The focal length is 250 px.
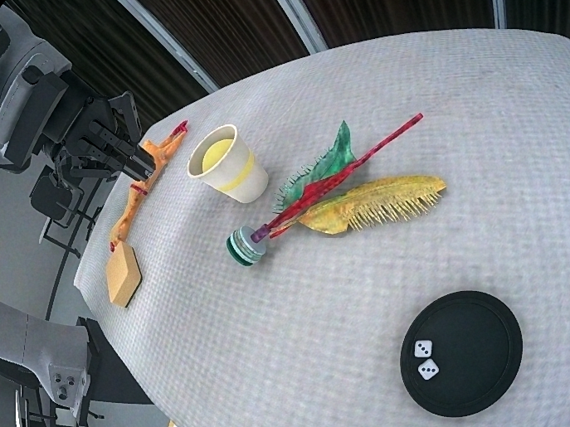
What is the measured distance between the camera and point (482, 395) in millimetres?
93

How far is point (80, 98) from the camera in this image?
0.184 metres

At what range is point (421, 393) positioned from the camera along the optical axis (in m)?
0.116

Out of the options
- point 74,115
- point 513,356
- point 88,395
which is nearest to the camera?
point 513,356

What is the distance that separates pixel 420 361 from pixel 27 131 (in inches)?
14.44

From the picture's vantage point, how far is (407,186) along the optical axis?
0.193m

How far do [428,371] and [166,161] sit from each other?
1.847ft

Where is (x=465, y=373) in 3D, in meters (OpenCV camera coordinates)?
(0.116, 0.103, 0.110)

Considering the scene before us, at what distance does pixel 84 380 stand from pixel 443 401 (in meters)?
0.579

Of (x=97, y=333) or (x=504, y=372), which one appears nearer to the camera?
(x=504, y=372)

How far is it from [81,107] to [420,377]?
38.2 cm

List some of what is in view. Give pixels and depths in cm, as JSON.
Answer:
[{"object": "orange rubber chicken", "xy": [168, 151], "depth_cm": 50.1}, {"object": "feather shuttlecock", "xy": [335, 217], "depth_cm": 21.7}, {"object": "white paper cup", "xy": [239, 150], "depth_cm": 24.7}, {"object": "dice dish", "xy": [471, 354], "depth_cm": 11.4}, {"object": "tan rectangular block", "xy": [127, 270], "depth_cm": 33.3}]

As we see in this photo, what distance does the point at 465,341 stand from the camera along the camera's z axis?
0.121 metres

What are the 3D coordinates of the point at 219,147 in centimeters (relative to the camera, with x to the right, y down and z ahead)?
(-6.9, -6.9, 25.2)

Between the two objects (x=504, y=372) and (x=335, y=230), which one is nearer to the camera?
(x=504, y=372)

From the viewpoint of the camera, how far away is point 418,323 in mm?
141

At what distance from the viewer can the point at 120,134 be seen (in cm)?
24.8

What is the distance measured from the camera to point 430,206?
0.588ft
